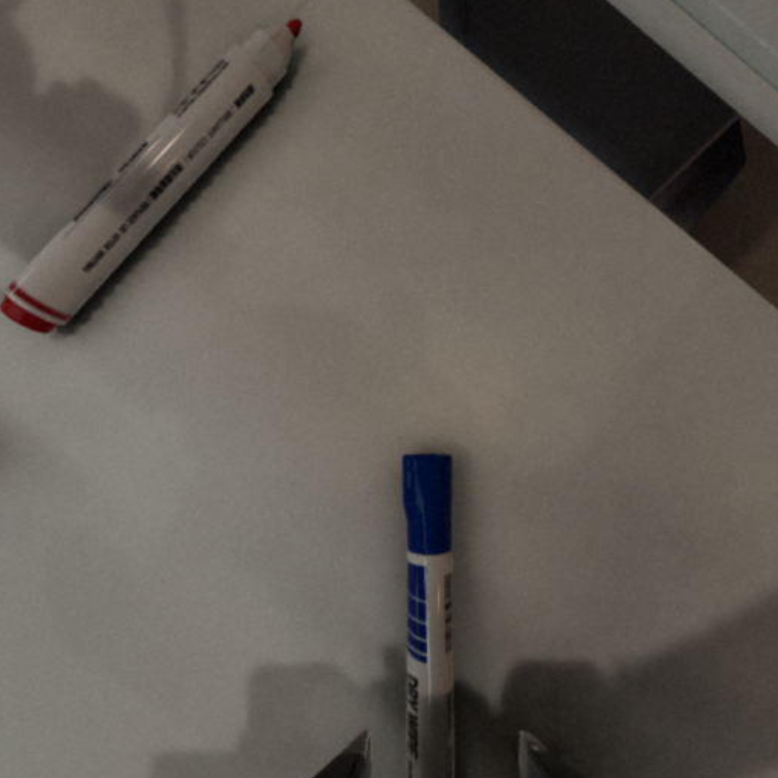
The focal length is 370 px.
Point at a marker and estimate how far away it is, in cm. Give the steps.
Position in the image: (423, 743)
Edges: (407, 742), (454, 742)
Apparent size = 454 − 407 = 47 px
Actual size ≈ 1.4 cm
Distance from the camera = focal length × actual size / apparent size = 370 × 1.4 / 47 = 11.0 cm
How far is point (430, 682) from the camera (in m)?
0.111
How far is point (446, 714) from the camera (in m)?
0.112
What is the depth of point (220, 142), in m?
0.123
